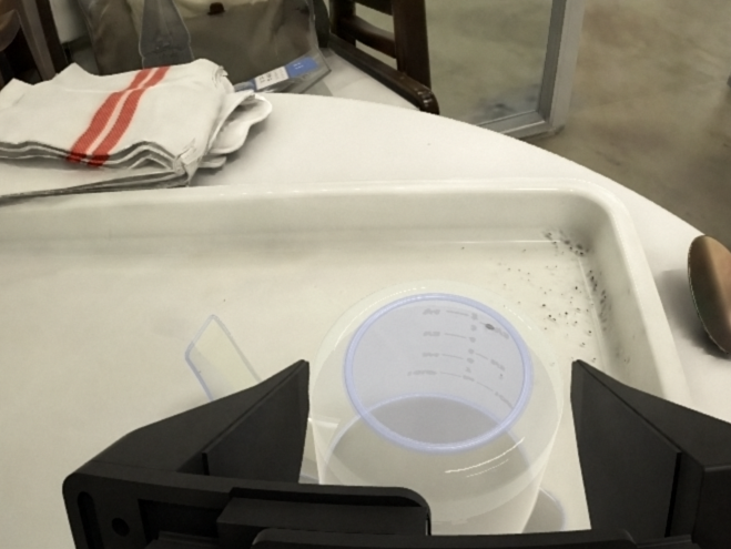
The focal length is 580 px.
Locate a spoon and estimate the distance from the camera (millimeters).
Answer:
(727,296), 245 millimeters

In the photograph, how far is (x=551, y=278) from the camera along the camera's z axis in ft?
0.892

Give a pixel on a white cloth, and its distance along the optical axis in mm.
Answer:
(234, 115), 380 mm

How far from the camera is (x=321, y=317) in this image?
0.268 metres

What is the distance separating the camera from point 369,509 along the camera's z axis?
78 mm

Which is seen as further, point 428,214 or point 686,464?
point 428,214

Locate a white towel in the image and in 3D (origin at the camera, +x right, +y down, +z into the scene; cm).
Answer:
[44,138], at (-18.9, -7.7, 29.8)

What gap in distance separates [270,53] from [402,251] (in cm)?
50.4

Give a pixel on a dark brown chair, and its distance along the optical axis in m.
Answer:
(410,36), 0.674 m

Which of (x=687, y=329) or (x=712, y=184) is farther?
(x=712, y=184)

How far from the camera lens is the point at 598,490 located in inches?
4.94

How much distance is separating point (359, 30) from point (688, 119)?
4.546ft

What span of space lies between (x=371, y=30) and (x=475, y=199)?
602 mm

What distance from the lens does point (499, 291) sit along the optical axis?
0.885ft

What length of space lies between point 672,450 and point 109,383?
0.239m

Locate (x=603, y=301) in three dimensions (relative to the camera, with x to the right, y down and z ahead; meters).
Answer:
(0.111, 0.013, 0.254)

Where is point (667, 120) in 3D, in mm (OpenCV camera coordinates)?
(976, -509, 1665)

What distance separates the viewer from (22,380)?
25.4cm

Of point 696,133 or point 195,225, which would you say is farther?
point 696,133

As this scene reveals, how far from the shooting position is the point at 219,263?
0.297 meters

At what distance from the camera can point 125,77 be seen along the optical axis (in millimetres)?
389
